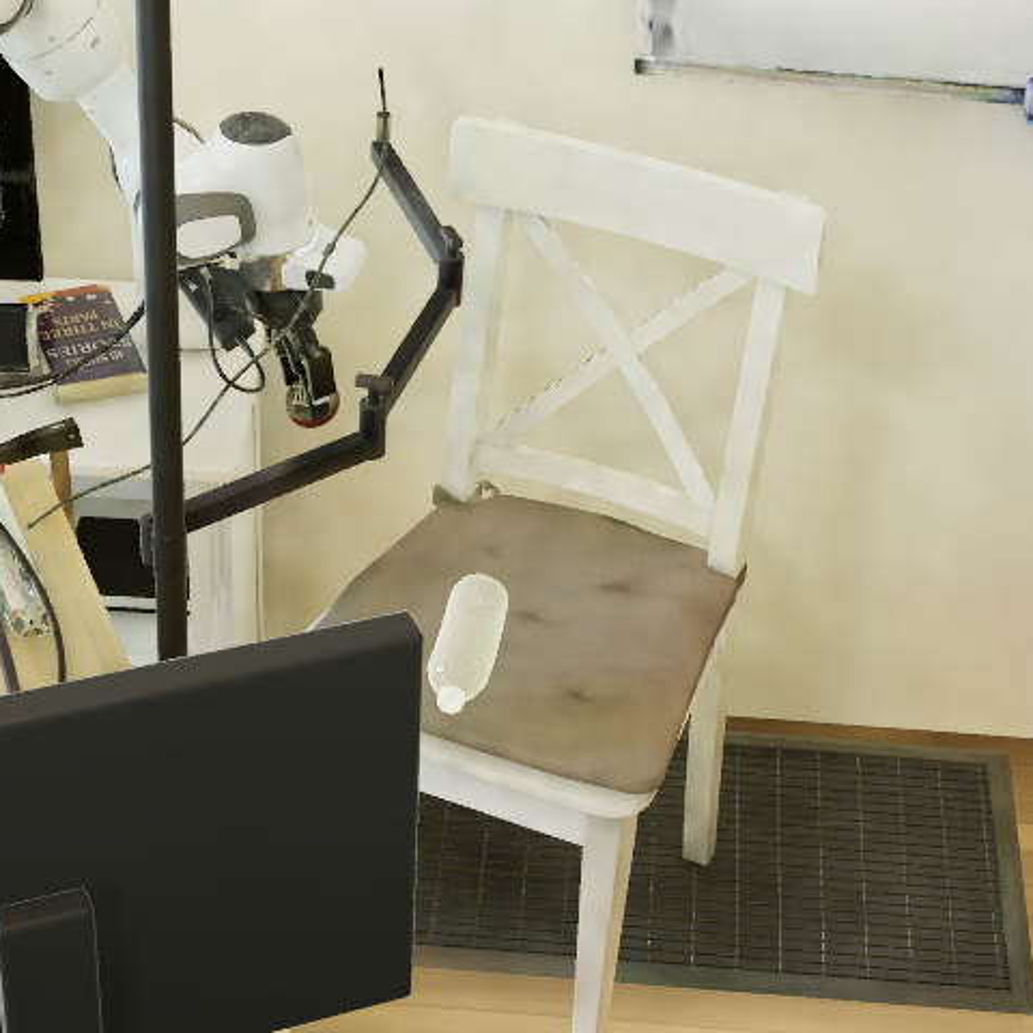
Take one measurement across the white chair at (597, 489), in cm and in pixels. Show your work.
Physical span ≈ 37.0 cm
Endpoints: (443, 461), (752, 519)
Span in pixels = √((752 - 443)² + (519 - 461)²) = 314 px
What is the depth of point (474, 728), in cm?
275.3
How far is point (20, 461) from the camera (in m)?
2.55
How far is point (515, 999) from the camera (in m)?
3.11
